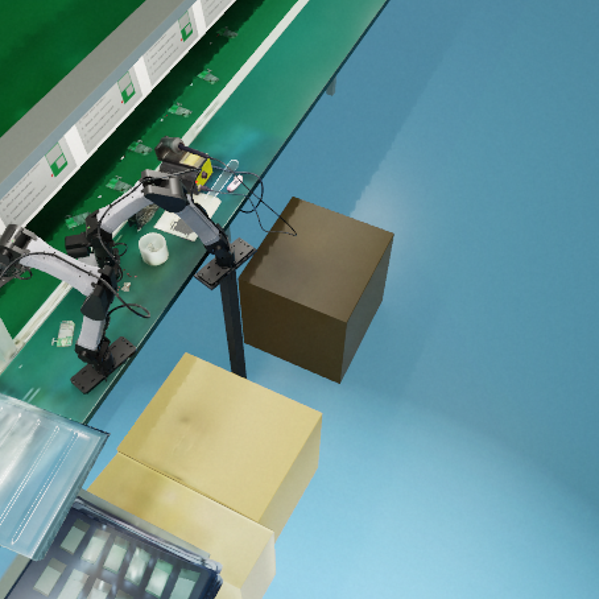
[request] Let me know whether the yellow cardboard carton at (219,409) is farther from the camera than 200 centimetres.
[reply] yes
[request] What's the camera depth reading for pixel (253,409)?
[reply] 247 centimetres
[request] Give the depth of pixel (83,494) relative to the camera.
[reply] 220 centimetres
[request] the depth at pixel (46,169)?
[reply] 201 centimetres
